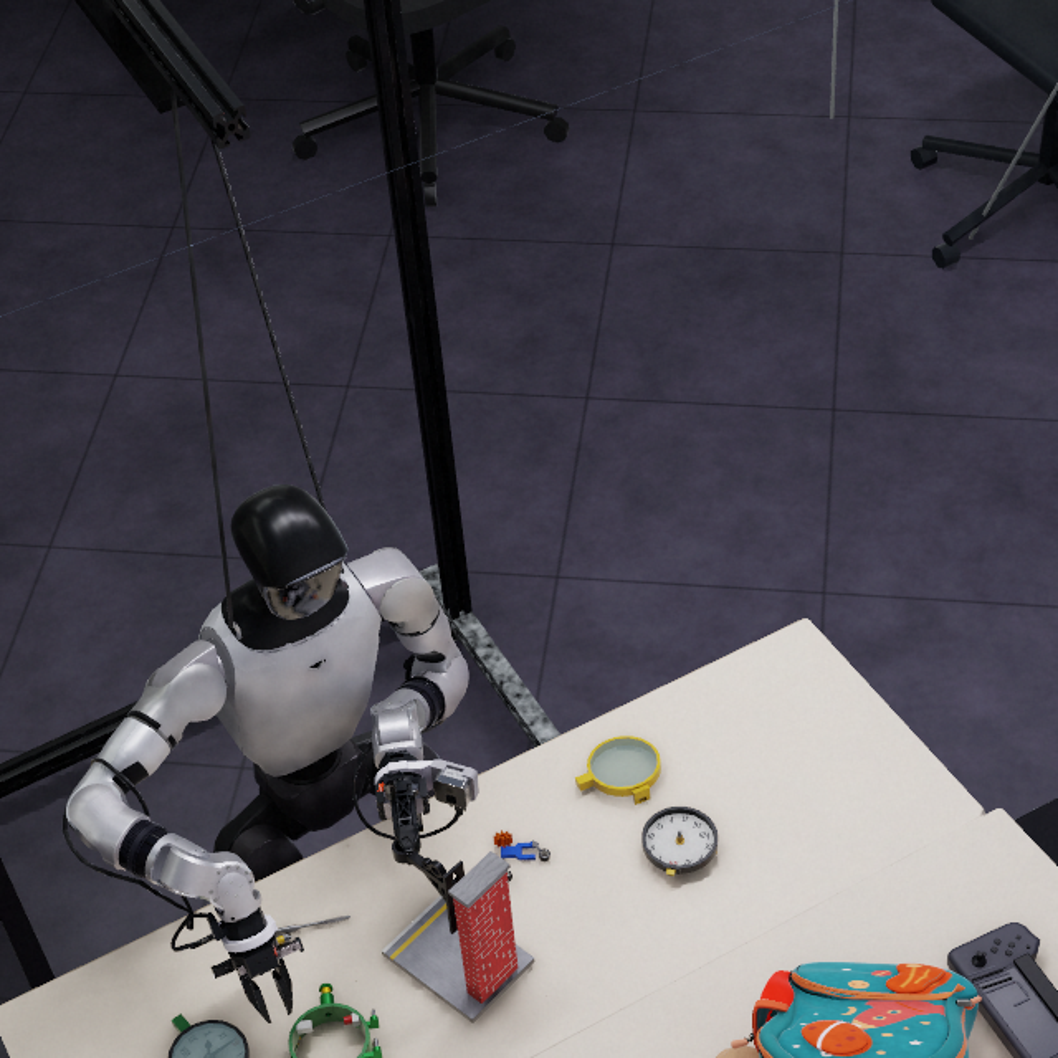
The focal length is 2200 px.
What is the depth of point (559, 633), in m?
4.083
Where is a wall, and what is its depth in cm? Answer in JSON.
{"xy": [475, 959], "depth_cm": 256.8}
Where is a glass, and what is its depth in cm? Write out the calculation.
Position in the image: (614, 757)
Endpoints: (587, 758), (659, 776)
Size in the image = √((659 − 587)² + (776 − 758)²) = 74 px
Real size ≈ 10.0 cm
Distance = focal length × real size / size in the image = 2200 × 10.0 / 74 = 297.3 cm
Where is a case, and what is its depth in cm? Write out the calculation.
Position in the image: (329, 1010)
Endpoints: (295, 1020), (378, 1020)
Size in the image = 378 − 295 = 83 px
Real size ≈ 9.9 cm
Distance = focal length × real size / size in the image = 2200 × 9.9 / 83 = 262.4 cm
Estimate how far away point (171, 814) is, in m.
3.846
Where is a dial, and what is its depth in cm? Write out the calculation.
Position in the image: (665, 835)
Endpoints: (641, 841), (717, 841)
Size in the image = 717 − 641 = 76 px
Real size ≈ 9.6 cm
Distance = focal length × real size / size in the image = 2200 × 9.6 / 76 = 277.9 cm
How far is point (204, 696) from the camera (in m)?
2.612
